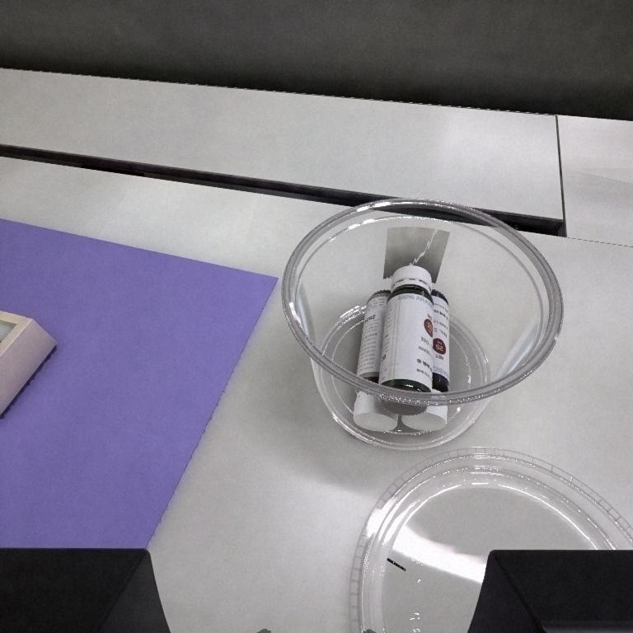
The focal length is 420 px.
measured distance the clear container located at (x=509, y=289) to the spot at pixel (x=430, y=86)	0.322 meters
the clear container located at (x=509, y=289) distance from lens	0.206 meters
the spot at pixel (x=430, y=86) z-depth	0.436 meters
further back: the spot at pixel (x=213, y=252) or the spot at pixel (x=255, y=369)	the spot at pixel (x=213, y=252)
